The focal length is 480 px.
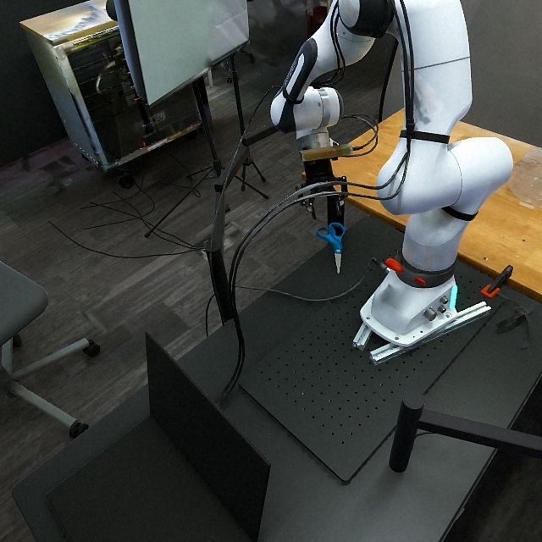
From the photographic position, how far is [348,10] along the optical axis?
81.1cm

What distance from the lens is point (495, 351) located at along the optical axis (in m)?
1.05

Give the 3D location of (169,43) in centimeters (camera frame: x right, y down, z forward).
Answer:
(-34.5, -77.6, 163.7)

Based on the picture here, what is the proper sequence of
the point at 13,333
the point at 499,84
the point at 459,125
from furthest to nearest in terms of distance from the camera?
the point at 499,84, the point at 459,125, the point at 13,333

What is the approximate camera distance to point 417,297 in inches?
39.51

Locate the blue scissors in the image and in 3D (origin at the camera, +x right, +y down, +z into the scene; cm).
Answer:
[334,238], at (17.8, -9.2, 135.0)

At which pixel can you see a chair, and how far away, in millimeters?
[21, 299], 1527 millimeters

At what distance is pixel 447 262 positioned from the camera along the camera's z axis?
973mm

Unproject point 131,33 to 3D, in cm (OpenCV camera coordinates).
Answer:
(-43.9, -74.9, 151.3)

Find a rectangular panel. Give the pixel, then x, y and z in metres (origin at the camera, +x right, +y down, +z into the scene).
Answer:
(153, 43), at (-0.386, -0.748, 1.577)

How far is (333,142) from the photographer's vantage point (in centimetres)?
132.7

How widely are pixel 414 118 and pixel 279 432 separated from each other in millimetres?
646

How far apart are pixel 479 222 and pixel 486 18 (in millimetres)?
942

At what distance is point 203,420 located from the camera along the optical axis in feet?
2.62

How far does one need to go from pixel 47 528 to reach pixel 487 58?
6.728ft

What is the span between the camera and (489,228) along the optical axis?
1.33 meters

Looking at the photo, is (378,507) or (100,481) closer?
(378,507)

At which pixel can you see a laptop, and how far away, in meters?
(157,496), 0.880 meters

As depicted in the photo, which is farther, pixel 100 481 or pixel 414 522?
pixel 100 481

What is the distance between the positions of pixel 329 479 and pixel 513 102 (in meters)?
1.66

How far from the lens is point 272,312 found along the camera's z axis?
1.19 m
